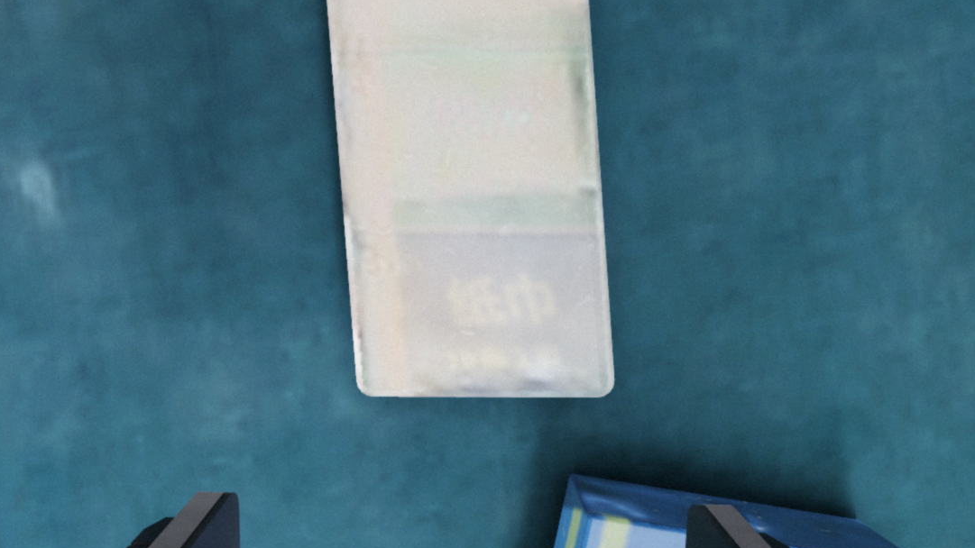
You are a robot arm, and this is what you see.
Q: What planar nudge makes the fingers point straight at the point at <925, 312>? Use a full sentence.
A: The lateral and vertical move bringing the gripper in line with the point at <925, 312> is 16.1 cm to the right and 2.7 cm up.
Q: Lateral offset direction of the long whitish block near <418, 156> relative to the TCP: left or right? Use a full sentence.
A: With respect to the fingers, the long whitish block near <418, 156> is located on the left.
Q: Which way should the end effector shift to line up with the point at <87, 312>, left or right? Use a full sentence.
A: From the hand's current position, the point at <87, 312> is to the left.
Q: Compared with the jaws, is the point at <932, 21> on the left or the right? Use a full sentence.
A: To grasp the point at <932, 21>, the jaws have to slide right.
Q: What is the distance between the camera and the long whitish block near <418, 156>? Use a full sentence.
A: The picture puts the long whitish block near <418, 156> at a depth of 21.5 cm.
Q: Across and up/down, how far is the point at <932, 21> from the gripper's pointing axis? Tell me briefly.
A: You'd move 15.9 cm to the right and 12.5 cm up.
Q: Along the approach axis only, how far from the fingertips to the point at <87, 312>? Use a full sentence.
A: Moving straight along its axis, the tool tip reaches the level of the point at <87, 312> after 12.2 cm.
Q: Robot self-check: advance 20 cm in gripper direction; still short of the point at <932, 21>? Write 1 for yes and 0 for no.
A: 0
